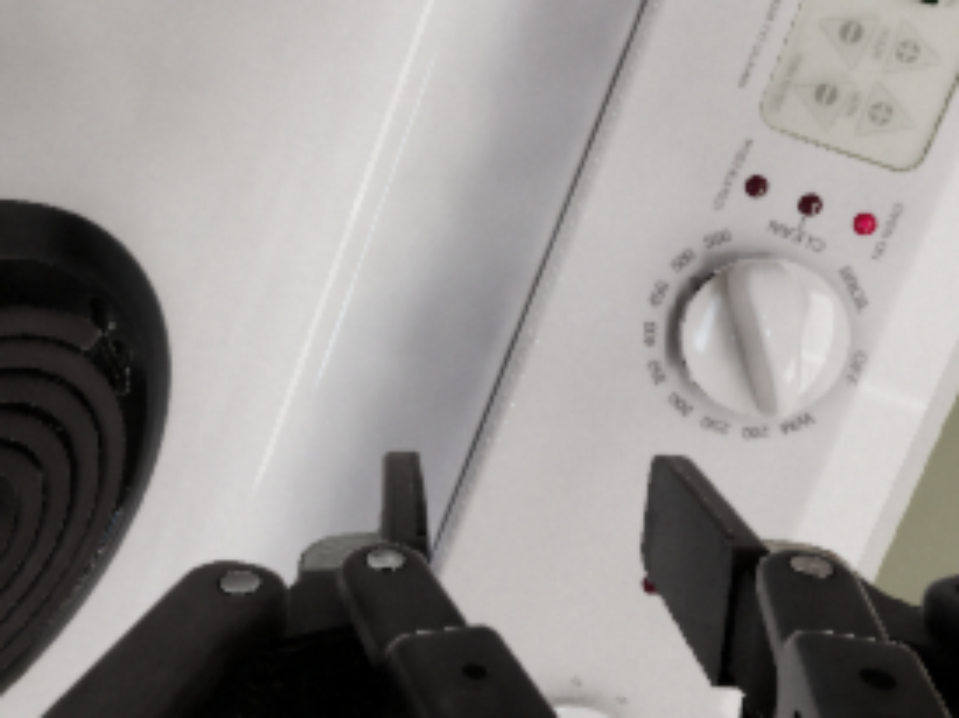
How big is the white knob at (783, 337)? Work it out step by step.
Actual size ≈ 5.1 cm
Edges: (679, 337), (850, 337)
Apparent size = 850 - 679 = 171 px
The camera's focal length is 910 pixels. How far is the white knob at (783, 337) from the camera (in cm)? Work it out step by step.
Depth = focal length × actual size / apparent size = 910 × 5.1 / 171 = 27.1 cm
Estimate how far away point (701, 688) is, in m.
0.307
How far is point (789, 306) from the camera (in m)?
0.270
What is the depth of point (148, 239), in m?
0.308
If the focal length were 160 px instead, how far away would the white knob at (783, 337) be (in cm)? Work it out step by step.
Depth = focal length × actual size / apparent size = 160 × 5.1 / 171 = 4.8 cm
